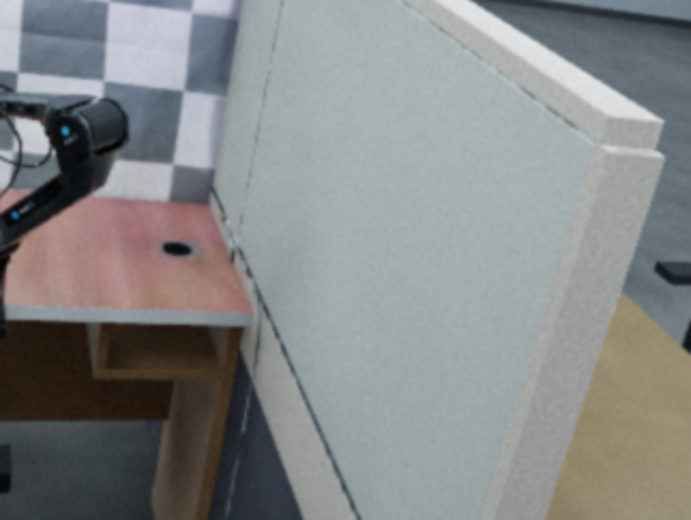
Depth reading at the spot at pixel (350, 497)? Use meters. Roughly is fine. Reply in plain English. The depth of the spot at pixel (350, 497) is 1.3 m.
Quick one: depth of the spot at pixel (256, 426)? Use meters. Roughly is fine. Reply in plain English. The range from the camera to the spot at pixel (256, 426) is 1.7 m.
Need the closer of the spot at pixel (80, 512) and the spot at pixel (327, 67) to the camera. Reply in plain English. In the depth comparison of the spot at pixel (80, 512) and the spot at pixel (327, 67), the closer one is the spot at pixel (327, 67).
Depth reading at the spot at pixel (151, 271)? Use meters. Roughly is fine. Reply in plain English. In this image, the depth of the spot at pixel (151, 271) is roughly 1.8 m.
